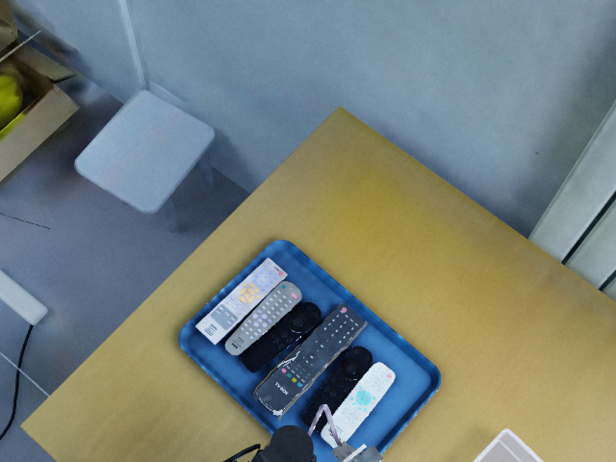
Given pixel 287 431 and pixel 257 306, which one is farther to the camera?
pixel 257 306

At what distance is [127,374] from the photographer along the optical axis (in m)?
1.338

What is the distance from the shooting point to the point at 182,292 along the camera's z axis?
4.601 ft

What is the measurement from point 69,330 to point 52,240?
10.50 inches

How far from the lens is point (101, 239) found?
2.265m

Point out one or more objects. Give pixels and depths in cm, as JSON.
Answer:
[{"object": "white remote", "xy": [216, 326], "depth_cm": 135.3}, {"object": "dark grey remote", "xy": [300, 364], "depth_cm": 132.6}, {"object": "slim black remote", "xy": [338, 381], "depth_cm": 132.6}]

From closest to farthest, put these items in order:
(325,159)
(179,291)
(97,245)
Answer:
(179,291)
(325,159)
(97,245)

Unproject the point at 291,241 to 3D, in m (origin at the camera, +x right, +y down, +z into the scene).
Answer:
(-0.029, 0.018, 1.450)

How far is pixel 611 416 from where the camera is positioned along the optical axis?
1336 mm

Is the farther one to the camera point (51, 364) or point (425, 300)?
point (51, 364)

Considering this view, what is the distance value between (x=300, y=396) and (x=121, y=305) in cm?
98.1

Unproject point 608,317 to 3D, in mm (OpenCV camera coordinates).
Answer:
(509, 146, 1410)

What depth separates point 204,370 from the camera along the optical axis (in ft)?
4.351

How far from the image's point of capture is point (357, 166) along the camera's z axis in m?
1.520

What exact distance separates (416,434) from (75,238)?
1278mm

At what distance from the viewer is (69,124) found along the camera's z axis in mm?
2418

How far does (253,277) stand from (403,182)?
1.091ft

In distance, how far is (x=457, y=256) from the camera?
1.449 metres
